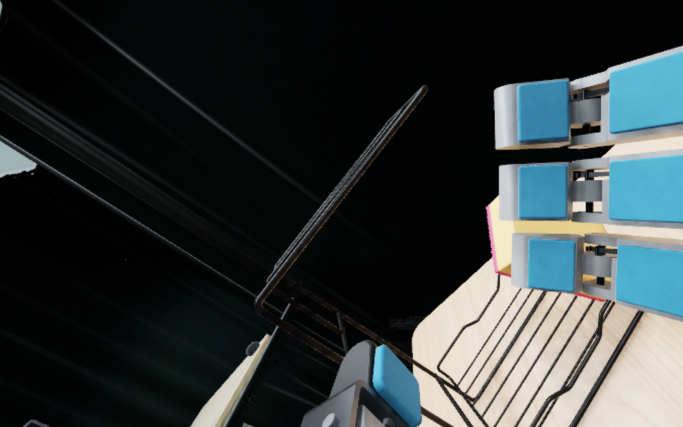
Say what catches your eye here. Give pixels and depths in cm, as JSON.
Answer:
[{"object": "black wire rack", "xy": [428, 414], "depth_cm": 21.2}]

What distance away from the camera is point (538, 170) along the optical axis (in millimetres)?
116

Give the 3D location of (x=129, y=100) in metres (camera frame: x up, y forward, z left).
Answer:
(0.498, 1.598, 0.891)

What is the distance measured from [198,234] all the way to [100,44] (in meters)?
0.94

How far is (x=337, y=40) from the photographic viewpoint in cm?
126.0

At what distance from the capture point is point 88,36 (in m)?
1.56

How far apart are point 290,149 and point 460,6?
903mm

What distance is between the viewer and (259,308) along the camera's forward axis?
0.20 metres

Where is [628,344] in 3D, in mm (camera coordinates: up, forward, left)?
(-109, 221, -241)

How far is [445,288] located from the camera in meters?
1.58

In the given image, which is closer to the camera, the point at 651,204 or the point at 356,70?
the point at 651,204

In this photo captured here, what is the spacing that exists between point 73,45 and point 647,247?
6.551 feet

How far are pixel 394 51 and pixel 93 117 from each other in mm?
1375

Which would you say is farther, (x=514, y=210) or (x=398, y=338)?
(x=398, y=338)

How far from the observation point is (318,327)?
1499 mm

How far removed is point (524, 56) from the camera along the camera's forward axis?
1.12m

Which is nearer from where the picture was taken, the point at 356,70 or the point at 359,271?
the point at 356,70

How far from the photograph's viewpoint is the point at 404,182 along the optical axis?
1418 mm
